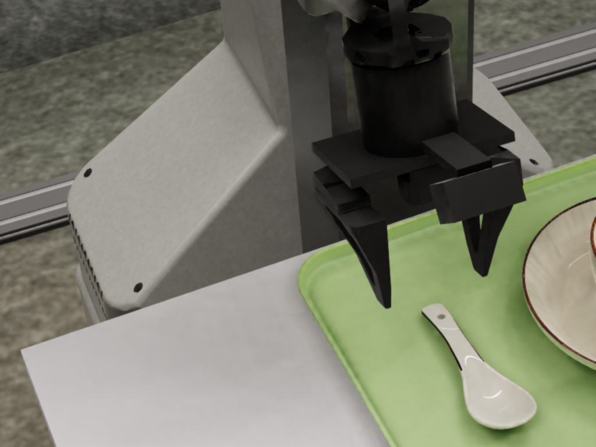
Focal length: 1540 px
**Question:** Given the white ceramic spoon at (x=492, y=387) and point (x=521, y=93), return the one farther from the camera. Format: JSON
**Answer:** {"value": "point (x=521, y=93)"}

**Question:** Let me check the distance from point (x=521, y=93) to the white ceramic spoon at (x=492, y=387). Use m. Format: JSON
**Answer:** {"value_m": 1.24}

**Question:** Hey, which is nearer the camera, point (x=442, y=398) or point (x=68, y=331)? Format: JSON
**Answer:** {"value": "point (x=442, y=398)"}

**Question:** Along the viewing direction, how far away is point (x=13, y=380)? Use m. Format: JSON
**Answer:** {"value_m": 1.89}

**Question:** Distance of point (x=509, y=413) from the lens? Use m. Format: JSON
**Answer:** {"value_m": 1.02}

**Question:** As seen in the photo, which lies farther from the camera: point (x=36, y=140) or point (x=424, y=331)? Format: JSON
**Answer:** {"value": "point (x=36, y=140)"}

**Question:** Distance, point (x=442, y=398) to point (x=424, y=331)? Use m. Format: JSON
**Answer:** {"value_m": 0.06}

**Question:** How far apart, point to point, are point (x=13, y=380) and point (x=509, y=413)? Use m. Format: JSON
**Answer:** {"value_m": 1.00}

